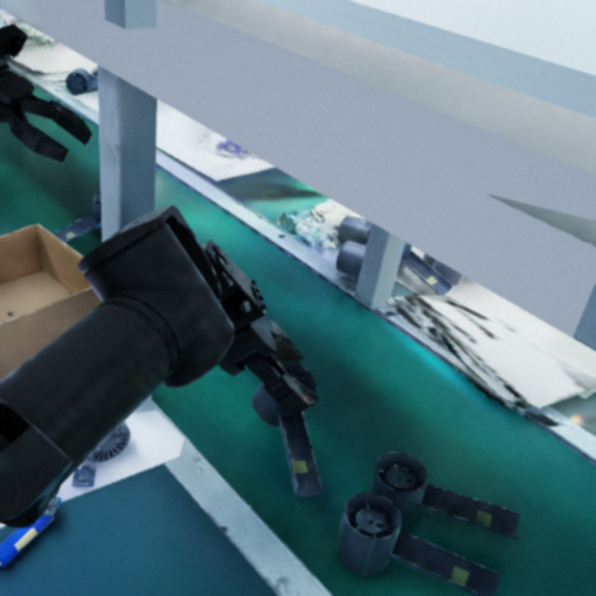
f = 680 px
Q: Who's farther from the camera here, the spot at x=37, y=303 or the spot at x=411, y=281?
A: The spot at x=411, y=281
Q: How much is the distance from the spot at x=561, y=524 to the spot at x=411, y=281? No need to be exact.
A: 53 cm
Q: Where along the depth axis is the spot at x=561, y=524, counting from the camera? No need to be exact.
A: 81 cm
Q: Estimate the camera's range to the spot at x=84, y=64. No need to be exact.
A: 211 cm
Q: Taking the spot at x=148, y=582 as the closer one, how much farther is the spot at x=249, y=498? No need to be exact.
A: 11 cm
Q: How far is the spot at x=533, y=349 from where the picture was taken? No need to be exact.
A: 107 cm
